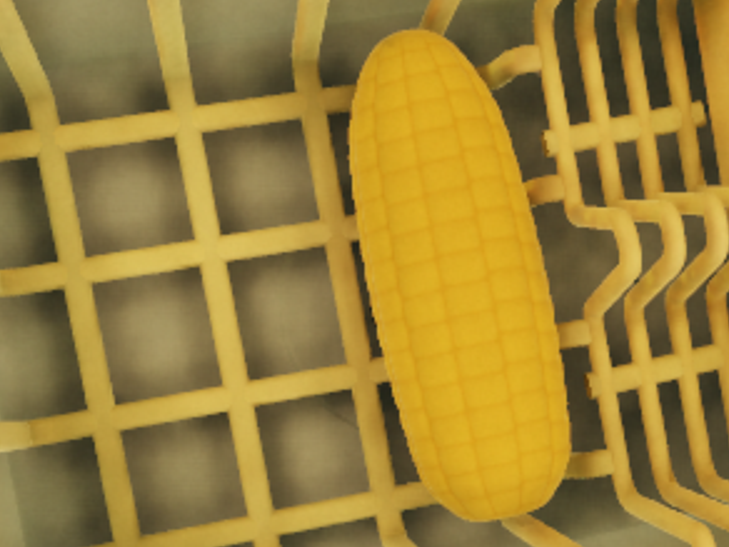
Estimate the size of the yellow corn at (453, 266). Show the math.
Physical span ≈ 8.9 cm
Edges: (403, 30), (507, 516)
Span in pixels = √((507 - 403)² + (516 - 30)²) = 497 px
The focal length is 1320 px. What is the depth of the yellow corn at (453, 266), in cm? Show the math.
Depth = focal length × physical span / span in pixels = 1320 × 8.9 / 497 = 23.6 cm
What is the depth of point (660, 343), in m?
0.282
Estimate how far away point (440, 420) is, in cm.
23.6
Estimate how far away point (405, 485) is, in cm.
26.4
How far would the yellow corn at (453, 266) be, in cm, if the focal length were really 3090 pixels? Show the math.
Depth = focal length × physical span / span in pixels = 3090 × 8.9 / 497 = 55.3 cm
